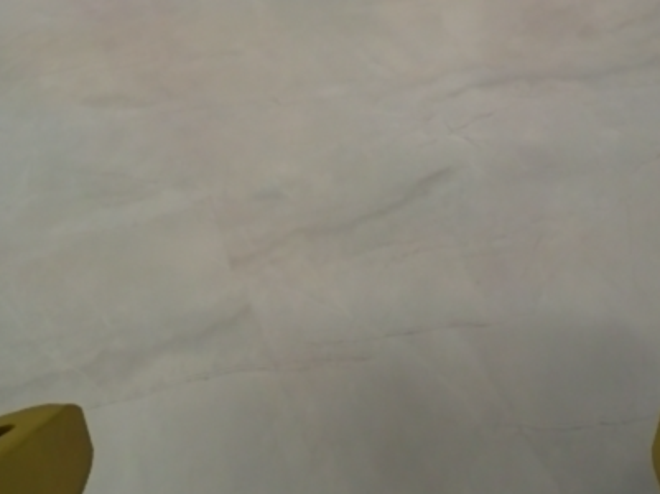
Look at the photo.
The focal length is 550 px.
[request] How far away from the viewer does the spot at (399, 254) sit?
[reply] 7.9 in
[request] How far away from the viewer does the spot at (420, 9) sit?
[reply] 11.6 in
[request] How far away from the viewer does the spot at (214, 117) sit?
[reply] 10.5 in
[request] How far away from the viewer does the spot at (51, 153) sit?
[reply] 10.6 in
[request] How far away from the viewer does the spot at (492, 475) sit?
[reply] 6.1 in
